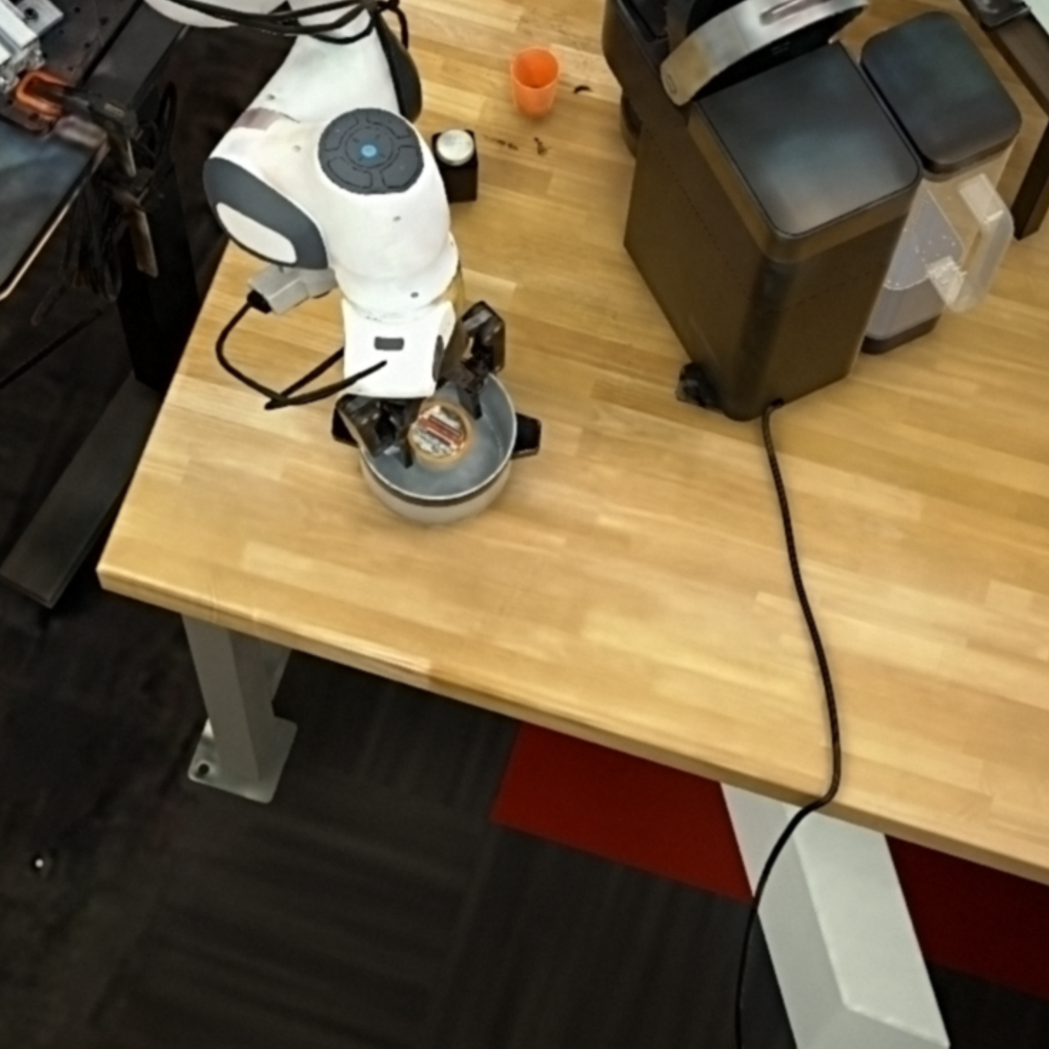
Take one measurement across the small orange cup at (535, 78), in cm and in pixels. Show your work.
Real size ~ 5.9 cm
Edge pixels: (535, 47), (535, 117)
Size in pixels = 117 - 47 = 70 px
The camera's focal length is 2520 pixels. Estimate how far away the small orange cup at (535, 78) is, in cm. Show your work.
Distance = focal length * real size / size in pixels = 2520 * 5.9 / 70 = 212.4 cm
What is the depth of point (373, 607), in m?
1.964
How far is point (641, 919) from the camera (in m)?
2.611
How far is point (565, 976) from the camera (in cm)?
259.1
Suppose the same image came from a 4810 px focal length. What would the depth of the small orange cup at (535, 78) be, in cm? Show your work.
Distance = focal length * real size / size in pixels = 4810 * 5.9 / 70 = 405.4 cm
